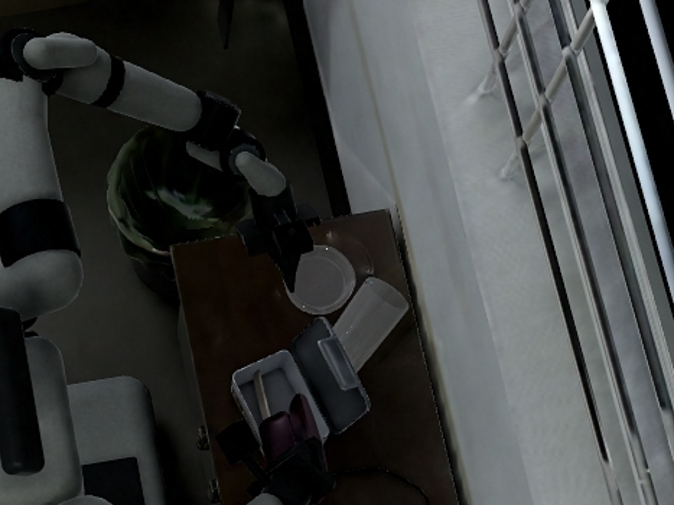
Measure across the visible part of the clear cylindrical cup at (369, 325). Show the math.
True size ≈ 6.7 cm
Endpoints: (346, 307), (385, 338)
Apparent size = √((385 - 346)² + (338 - 307)²) = 50 px
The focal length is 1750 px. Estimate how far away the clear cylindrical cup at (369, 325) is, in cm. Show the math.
Distance from the camera = focal length × true size / apparent size = 1750 × 6.7 / 50 = 234.5 cm
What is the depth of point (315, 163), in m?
2.98
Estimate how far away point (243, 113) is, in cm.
300.0
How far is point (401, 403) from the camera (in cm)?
241.7
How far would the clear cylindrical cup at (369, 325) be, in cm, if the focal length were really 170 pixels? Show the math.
Distance from the camera = focal length × true size / apparent size = 170 × 6.7 / 50 = 22.8 cm
